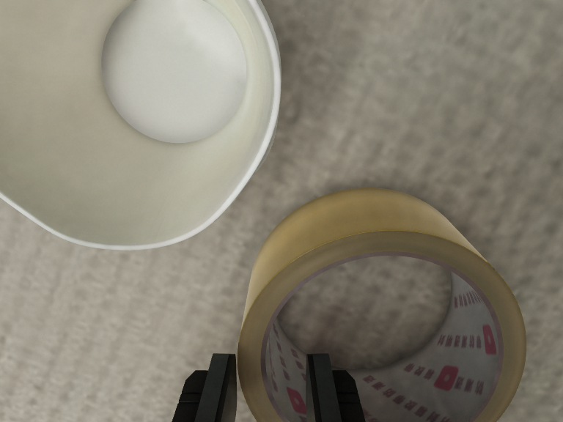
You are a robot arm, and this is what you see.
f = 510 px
Not the pixel distance, the real one: how far is the yellow tape roll at (427, 383) from the spot at (61, 201)? Round it. Answer: 15 cm
Which of the spot at (4, 171) and the yellow tape roll at (427, 383) is the camera farther from? Answer: The yellow tape roll at (427, 383)
From the camera, how far is the spot at (194, 172)? Round it. Answer: 15 cm
